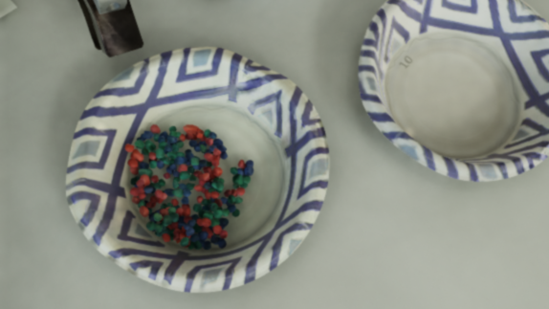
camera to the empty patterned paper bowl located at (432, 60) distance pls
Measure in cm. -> Roughly 36.2 cm
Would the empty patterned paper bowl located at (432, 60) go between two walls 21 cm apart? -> Yes
